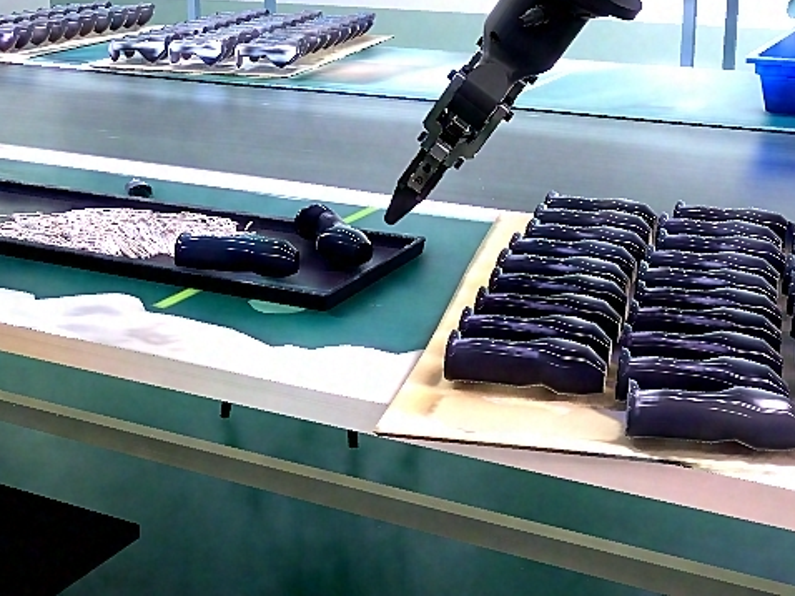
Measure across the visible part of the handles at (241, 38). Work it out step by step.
True size ≈ 37.1 cm
Edge pixels: (123, 38), (355, 38)
Size in the image = 355 − 123 = 232 px
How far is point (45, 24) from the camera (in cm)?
207.9
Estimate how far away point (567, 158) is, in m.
1.32
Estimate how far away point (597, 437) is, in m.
0.67
